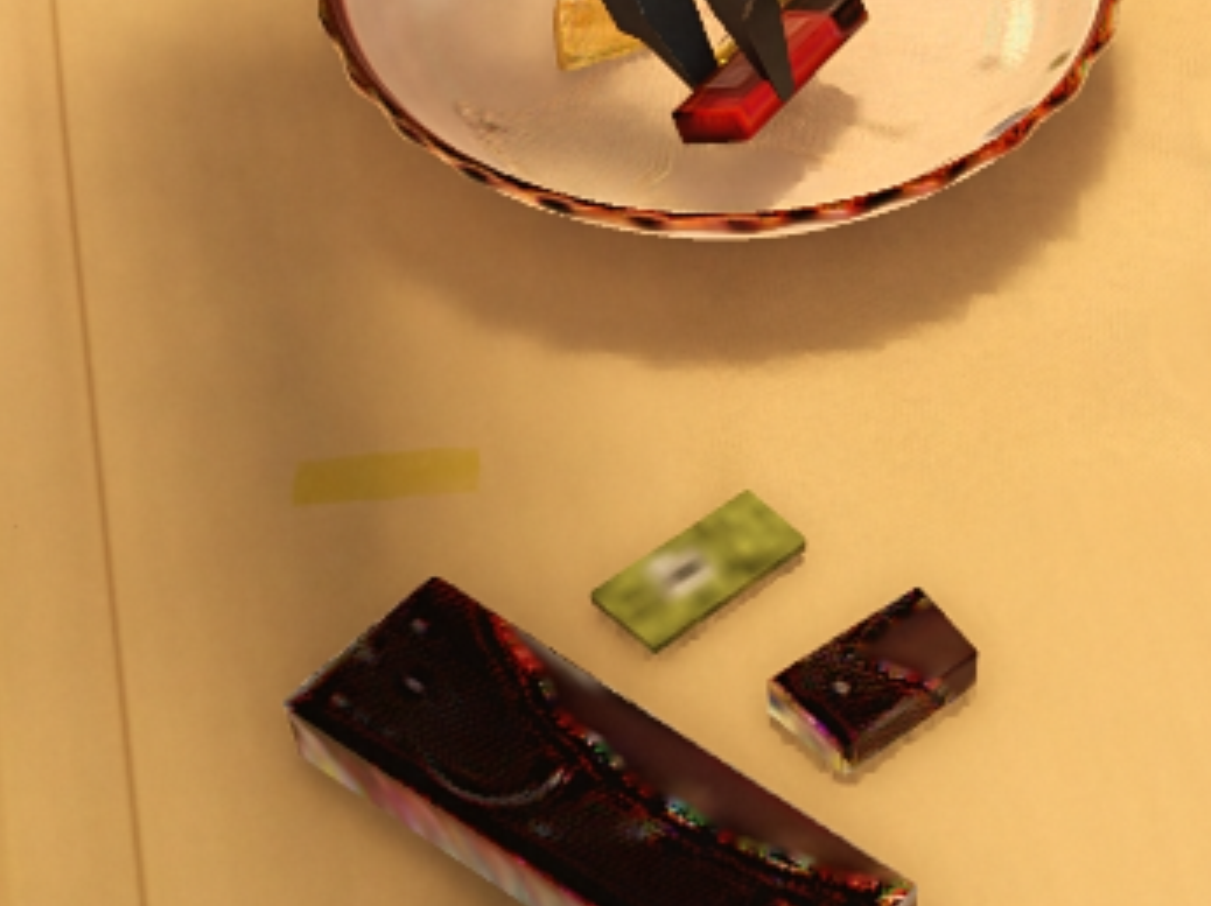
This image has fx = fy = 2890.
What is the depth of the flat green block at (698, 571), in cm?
76.7
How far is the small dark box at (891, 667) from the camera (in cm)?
72.2
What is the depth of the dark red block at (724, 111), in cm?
77.7
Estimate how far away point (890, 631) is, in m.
0.709
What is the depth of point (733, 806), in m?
0.669
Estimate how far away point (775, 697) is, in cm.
70.2
